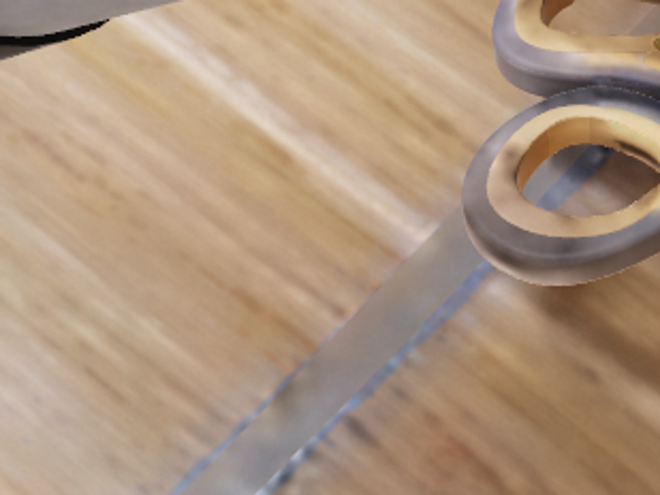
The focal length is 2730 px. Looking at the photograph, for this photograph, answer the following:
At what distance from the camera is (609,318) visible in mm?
668

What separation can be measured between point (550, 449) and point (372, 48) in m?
0.12

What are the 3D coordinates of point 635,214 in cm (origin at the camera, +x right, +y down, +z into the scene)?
(6.9, -0.8, 61.6)

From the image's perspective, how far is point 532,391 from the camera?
0.66m

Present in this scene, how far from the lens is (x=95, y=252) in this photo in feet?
2.27

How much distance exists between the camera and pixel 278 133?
70.4 centimetres

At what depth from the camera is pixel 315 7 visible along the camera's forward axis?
2.371 feet

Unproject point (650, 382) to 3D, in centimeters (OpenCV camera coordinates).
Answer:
(7.7, 3.3, 65.8)

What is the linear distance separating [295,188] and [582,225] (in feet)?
0.34

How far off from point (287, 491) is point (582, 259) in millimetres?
96

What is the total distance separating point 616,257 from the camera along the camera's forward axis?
61.5 centimetres

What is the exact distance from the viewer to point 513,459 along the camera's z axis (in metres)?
0.65

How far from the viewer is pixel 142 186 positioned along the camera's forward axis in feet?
2.30

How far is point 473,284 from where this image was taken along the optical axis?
676 mm

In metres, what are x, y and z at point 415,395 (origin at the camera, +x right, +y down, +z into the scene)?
(0.021, 0.036, 0.662)
